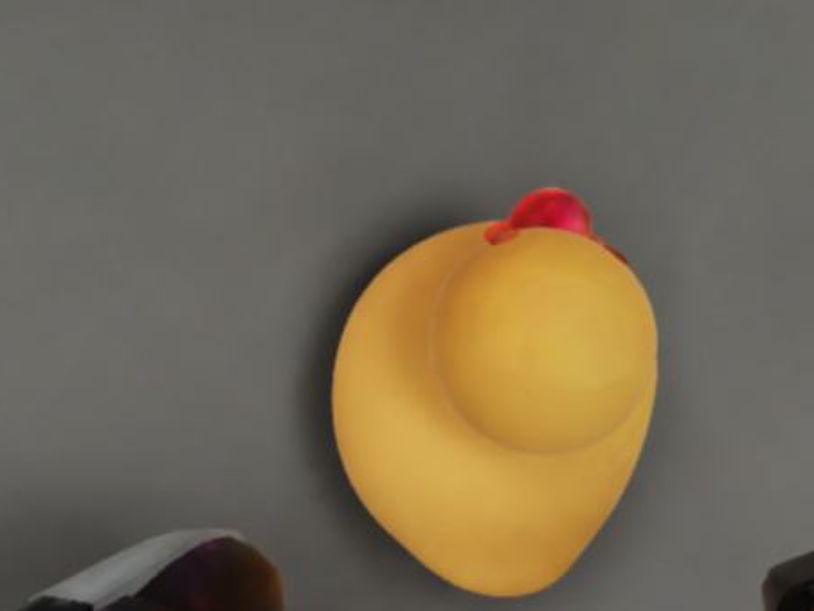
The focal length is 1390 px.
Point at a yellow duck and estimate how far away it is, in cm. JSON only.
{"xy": [505, 442], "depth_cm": 24.2}
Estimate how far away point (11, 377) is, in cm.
27.8
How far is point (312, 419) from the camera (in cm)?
29.0
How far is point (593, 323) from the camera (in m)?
0.23
